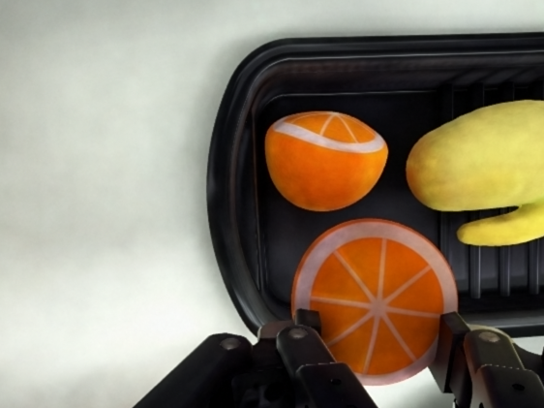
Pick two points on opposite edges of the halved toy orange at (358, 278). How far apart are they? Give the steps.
True size ≈ 5.2 cm
Opposite edges: (315, 239), (436, 349)
Size in pixels = √((436 − 315)² + (349 − 239)²) = 164 px
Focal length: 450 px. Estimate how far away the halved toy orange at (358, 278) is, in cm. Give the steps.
Depth = focal length × true size / size in pixels = 450 × 5.2 / 164 = 14.3 cm
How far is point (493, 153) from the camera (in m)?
0.198
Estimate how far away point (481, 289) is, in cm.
26.2
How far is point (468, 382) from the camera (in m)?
0.125
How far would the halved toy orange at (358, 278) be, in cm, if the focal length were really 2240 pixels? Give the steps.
Depth = focal length × true size / size in pixels = 2240 × 5.2 / 164 = 71.0 cm
